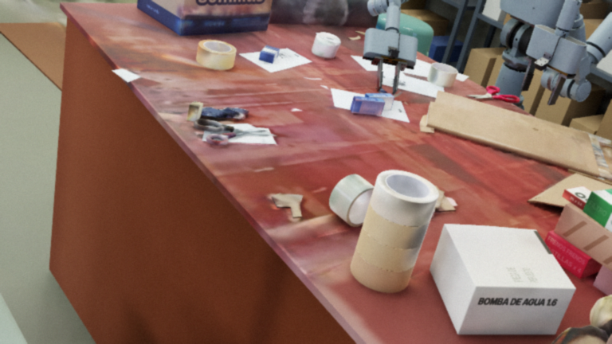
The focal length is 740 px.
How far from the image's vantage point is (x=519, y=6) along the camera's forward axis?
2.563 metres

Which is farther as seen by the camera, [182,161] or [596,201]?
[182,161]

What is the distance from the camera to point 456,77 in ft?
8.100

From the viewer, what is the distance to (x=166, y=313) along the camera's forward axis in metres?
1.998

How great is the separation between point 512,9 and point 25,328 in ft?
6.443

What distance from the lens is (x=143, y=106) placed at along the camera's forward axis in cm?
195.1

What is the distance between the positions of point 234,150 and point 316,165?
0.619ft

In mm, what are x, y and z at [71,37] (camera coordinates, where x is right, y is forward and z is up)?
(-716, 2271, 412)

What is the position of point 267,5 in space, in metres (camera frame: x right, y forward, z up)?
(-0.125, 2.409, 0.538)

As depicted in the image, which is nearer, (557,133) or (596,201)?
(596,201)

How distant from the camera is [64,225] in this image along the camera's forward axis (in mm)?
2534

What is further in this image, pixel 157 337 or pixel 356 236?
pixel 157 337

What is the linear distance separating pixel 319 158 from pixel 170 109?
0.378 m

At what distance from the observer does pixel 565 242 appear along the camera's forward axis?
151.7 cm

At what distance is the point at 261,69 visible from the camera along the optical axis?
7.040 feet

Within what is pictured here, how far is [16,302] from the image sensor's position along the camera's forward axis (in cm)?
252.9

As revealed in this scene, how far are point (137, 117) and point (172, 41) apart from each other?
1.056 feet
